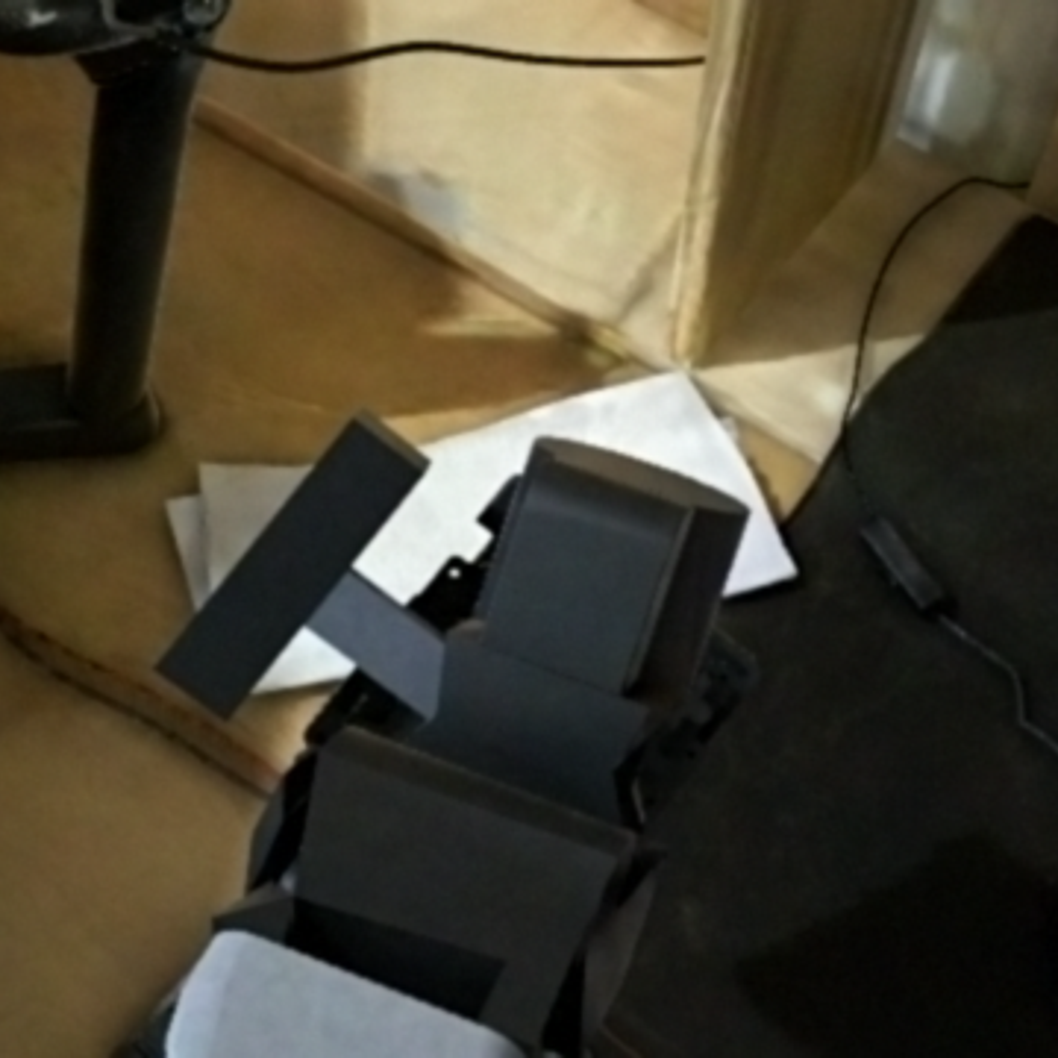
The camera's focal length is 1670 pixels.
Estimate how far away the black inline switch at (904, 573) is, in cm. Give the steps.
Actual size ≈ 5.8 cm
Endpoints: (864, 523), (934, 610)
Size in pixels = √((934 - 864)² + (610 - 523)²) = 112 px
Distance = focal length × actual size / size in pixels = 1670 × 5.8 / 112 = 86.5 cm
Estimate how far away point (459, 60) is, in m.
1.041
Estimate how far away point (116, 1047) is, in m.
0.685
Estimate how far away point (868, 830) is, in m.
0.795
